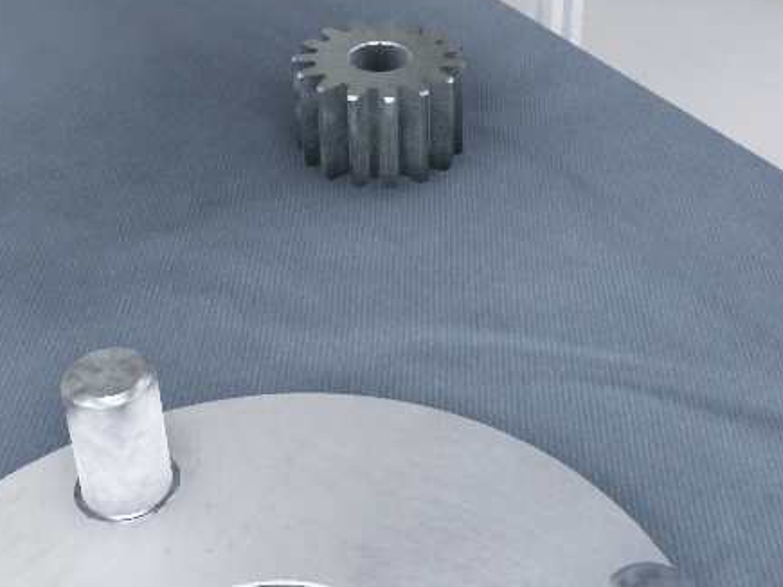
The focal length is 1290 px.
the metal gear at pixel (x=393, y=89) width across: 41 millimetres
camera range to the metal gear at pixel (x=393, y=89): 303 millimetres
